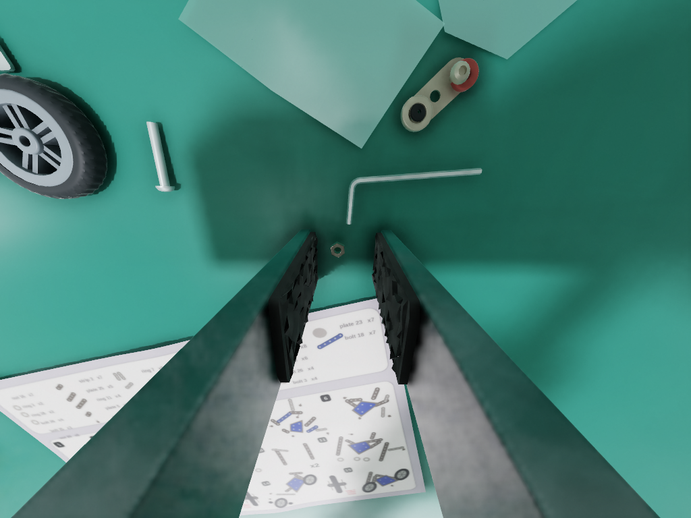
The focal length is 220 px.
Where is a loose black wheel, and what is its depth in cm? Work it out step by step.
Position in the image: (50, 164)
Endpoints: (53, 89), (53, 197)
Size in pixels = 197 - 89 = 108 px
Actual size: about 3.4 cm
Distance from the camera = focal length * actual size / size in pixels = 220 * 3.4 / 108 = 6.9 cm
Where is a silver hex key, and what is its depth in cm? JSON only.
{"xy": [431, 175], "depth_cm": 7.8}
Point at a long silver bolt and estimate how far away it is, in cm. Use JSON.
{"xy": [154, 143], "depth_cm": 7.4}
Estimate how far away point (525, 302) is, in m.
0.100
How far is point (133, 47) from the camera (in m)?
0.067
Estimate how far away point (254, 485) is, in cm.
15.4
